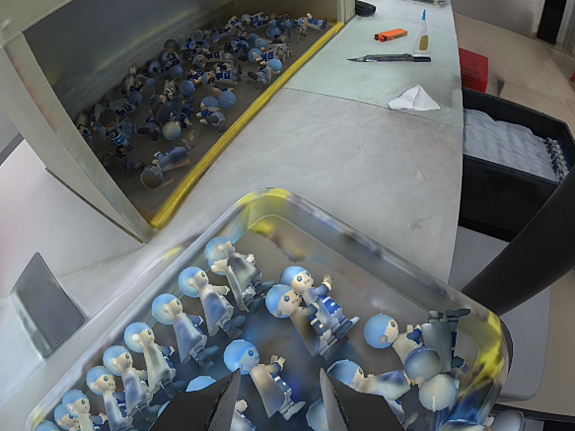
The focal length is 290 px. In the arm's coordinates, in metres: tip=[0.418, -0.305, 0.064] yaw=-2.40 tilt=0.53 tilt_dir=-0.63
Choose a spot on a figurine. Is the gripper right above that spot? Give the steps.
Figurine: at (303, 287)
Where the gripper would land: (299, 379)
Gap right in the picture ≈ 0.005 m
Gap up in the picture ≈ 0.063 m
Picture right, in the arm's axes = (cos(yaw), sin(yaw)) = (cos(-2.40), sin(-2.40)) = (-0.737, -0.675)
Picture up, in the arm's axes = (-sin(yaw), cos(yaw)) = (0.675, -0.737)
Move = gap right × picture right + gap up × picture up = 0.005 × (-0.737, -0.675) + 0.063 × (0.675, -0.737) = (0.039, -0.050) m
Target = tip + move = (0.418, -0.305) + (0.039, -0.050) = (0.457, -0.355) m
Length of the move = √(0.039² + (-0.050)²) = 0.063 m
Lined up (within 0.02 m)? 0.063 ≥ 0.02, so no
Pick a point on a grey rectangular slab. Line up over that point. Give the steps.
Grey rectangular slab: at (52, 315)
Where the gripper would land: (299, 379)
Gap right in the picture ≈ -0.253 m
Gap up in the picture ≈ 0.029 m
Picture right, in the arm's axes = (cos(yaw), sin(yaw)) = (cos(-2.40), sin(-2.40)) = (-0.737, -0.675)
Picture up, in the arm's axes = (-sin(yaw), cos(yaw)) = (0.675, -0.737)
Move = gap right × picture right + gap up × picture up = -0.253 × (-0.737, -0.675) + 0.029 × (0.675, -0.737) = (0.206, 0.149) m
Target = tip + move = (0.418, -0.305) + (0.206, 0.149) = (0.624, -0.156) m
Length of the move = √(0.206² + 0.149²) = 0.254 m
Lined up already (within 0.02 m)? 0.254 ≥ 0.02, so no
